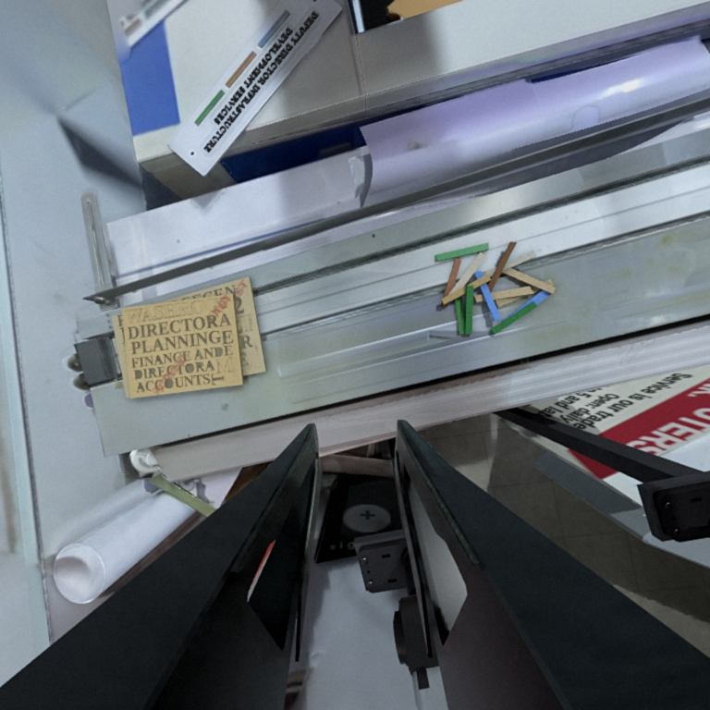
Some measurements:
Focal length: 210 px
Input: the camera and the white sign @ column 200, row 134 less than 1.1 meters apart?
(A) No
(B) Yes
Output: B
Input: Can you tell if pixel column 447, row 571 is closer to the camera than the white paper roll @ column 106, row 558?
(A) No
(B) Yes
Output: B
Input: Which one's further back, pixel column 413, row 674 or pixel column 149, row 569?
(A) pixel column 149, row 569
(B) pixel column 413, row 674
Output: B
